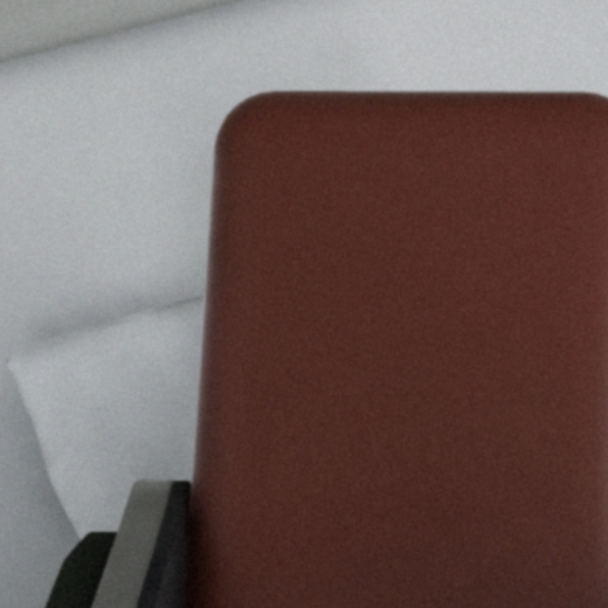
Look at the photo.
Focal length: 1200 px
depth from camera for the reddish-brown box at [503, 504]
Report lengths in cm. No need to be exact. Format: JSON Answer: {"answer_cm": 13}
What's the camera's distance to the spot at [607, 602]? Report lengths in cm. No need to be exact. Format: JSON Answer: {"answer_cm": 13}
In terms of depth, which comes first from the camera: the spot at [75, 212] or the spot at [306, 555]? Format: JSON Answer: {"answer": "spot at [306, 555]"}
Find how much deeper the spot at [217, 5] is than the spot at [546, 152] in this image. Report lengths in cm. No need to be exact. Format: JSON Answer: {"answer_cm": 17}
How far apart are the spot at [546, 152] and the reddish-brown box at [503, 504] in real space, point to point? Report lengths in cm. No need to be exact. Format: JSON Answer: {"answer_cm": 4}
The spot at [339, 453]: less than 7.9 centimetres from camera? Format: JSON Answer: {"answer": false}
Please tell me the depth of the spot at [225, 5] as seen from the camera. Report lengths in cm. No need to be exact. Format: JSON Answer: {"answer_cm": 32}
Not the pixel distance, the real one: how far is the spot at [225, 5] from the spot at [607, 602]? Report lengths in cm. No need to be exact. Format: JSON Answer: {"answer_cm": 22}
